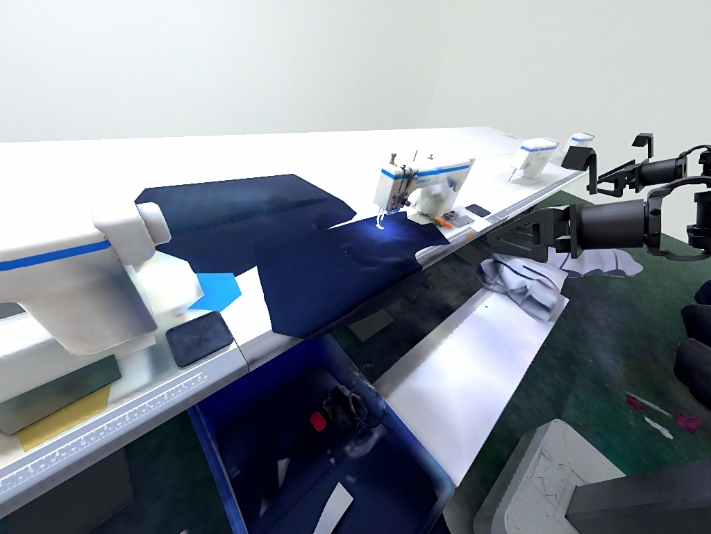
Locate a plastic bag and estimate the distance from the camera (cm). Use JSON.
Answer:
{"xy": [336, 411], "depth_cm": 74.9}

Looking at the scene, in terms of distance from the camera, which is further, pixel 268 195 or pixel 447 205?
pixel 447 205

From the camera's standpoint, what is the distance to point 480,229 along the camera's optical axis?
1.062 m

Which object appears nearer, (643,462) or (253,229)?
(253,229)

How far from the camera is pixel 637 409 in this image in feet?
4.460

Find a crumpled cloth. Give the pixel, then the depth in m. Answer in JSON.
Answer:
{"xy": [509, 277], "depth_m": 1.244}

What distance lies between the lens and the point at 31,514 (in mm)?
707

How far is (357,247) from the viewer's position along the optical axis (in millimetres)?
815

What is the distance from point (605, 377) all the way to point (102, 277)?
7.366ft

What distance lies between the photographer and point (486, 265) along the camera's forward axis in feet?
4.206

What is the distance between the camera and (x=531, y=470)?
32.72 inches

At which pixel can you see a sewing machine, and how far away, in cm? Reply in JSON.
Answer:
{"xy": [445, 185], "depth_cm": 98.0}

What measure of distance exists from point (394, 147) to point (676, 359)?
7.378 ft

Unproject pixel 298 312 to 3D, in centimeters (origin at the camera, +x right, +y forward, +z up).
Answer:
(-13.2, 58.8, -10.6)

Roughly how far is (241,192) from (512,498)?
4.378 feet

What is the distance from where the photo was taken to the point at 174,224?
2.393 feet

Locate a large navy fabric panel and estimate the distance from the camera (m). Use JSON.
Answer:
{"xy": [337, 268], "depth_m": 0.722}

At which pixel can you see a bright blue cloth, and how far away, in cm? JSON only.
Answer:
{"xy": [226, 293], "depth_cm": 59.3}

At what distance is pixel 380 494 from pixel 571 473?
730mm

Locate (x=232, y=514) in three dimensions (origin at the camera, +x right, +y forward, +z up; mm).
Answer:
(-250, 513, -503)

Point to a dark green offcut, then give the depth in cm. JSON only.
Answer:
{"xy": [53, 401], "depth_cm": 38.5}

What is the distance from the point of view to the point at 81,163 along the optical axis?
2.935 feet
